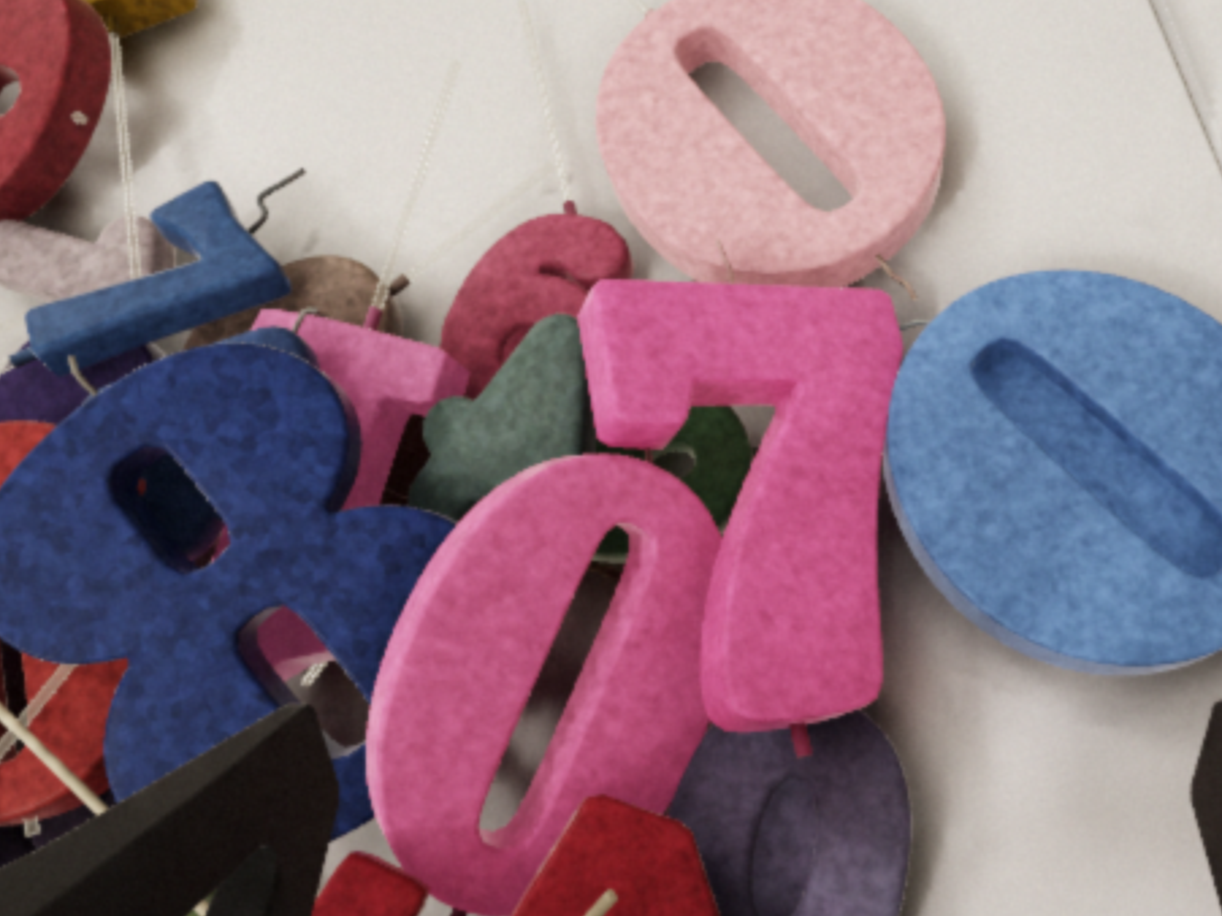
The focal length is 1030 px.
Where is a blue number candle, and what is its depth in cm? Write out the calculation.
Position in the image: (1068, 459)
Edge pixels: (1105, 274), (1105, 674)
Apparent size = 674 - 274 = 400 px
Actual size: about 7.0 cm
Depth = focal length * actual size / apparent size = 1030 * 7.0 / 400 = 18.0 cm
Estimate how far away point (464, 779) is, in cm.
15.2
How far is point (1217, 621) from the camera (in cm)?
16.0
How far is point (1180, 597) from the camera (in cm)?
16.2
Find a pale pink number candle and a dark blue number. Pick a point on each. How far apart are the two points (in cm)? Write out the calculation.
Pale pink number candle: pixel (646, 142), depth: about 20.5 cm
Dark blue number: pixel (90, 578), depth: about 15.9 cm
Gap across the image: about 11.9 cm
Depth gap = 20.5 - 15.9 = 4.6 cm
Total distance = sqrt(gap across the image^2 + depth gap^2) = sqrt(11.9^2 + 4.6^2) = 12.8 cm
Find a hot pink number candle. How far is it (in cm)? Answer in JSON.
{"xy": [440, 784], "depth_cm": 15.1}
